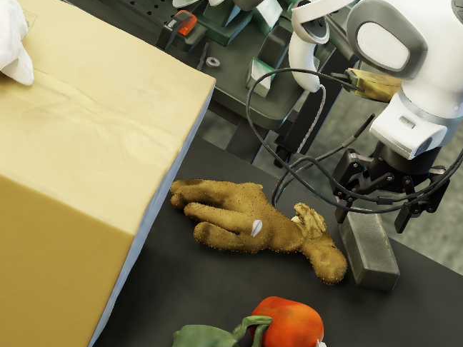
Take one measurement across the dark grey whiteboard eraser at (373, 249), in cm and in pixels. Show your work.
Physical size ≈ 5.7 cm
Opposite edges: (347, 258), (390, 244)
Apparent size = √((390 − 347)² + (258 − 244)²) = 45 px
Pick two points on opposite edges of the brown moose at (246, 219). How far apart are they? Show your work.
Physical size ≈ 21.8 cm
Opposite edges: (172, 196), (338, 248)
Apparent size = √((338 − 172)² + (248 − 196)²) = 174 px
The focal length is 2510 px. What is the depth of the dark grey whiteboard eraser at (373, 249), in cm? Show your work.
Depth = focal length × physical size ÷ apparent size = 2510 × 5.7 ÷ 45 = 317.9 cm
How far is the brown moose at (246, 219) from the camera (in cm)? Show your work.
Depth = focal length × physical size ÷ apparent size = 2510 × 21.8 ÷ 174 = 314.5 cm
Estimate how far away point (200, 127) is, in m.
4.671
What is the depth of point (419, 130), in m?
3.054
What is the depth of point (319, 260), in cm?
312.7
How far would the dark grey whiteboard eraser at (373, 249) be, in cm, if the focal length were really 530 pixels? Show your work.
Depth = focal length × physical size ÷ apparent size = 530 × 5.7 ÷ 45 = 67.1 cm
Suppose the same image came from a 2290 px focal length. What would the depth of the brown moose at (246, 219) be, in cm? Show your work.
Depth = focal length × physical size ÷ apparent size = 2290 × 21.8 ÷ 174 = 286.9 cm
